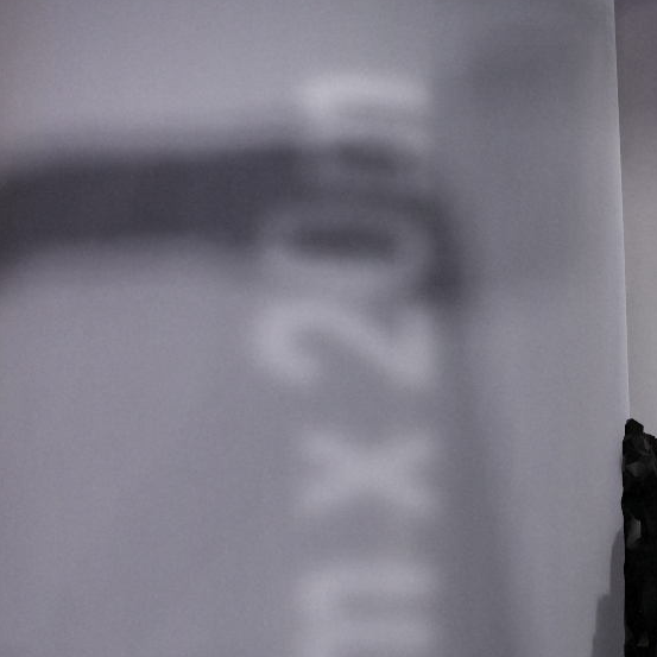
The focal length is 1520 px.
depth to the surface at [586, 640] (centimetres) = 9
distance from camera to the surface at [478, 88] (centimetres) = 9
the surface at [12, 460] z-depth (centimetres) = 8
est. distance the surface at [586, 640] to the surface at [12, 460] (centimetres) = 3
